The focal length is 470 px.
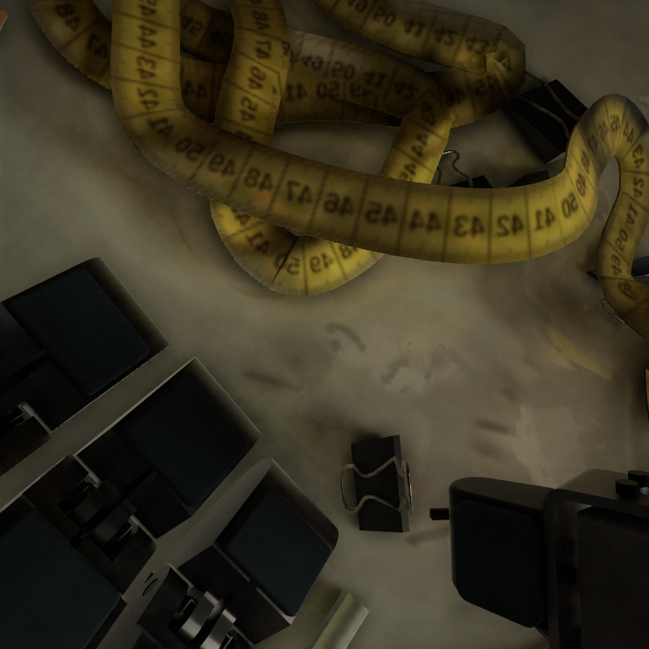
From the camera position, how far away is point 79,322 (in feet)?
0.298

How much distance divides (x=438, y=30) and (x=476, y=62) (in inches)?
0.64

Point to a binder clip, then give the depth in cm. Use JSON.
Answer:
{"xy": [376, 483], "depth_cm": 13.7}

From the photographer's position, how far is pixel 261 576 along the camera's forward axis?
0.095 metres

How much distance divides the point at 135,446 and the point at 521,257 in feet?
0.309

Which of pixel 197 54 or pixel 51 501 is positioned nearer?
pixel 51 501

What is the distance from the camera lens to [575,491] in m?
0.089

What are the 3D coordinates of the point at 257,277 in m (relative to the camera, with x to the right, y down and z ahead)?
(-0.019, -0.013, 0.130)

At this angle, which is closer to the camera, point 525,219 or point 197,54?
point 525,219

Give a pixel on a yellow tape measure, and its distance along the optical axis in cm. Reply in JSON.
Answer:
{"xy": [150, 97], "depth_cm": 11.9}

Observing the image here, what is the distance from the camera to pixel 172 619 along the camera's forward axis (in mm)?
93

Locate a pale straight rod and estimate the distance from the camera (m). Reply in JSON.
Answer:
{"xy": [347, 614], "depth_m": 0.130}

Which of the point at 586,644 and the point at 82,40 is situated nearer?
the point at 586,644

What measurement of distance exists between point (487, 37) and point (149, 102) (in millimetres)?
102

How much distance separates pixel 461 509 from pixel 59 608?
0.077 meters

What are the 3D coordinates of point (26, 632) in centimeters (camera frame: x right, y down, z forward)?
(-4.3, 4.4, 6.8)

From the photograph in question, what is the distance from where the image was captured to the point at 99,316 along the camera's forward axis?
9.3cm

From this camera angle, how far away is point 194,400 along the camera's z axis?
3.98 inches

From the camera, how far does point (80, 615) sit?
2.90 inches

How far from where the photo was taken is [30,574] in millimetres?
71
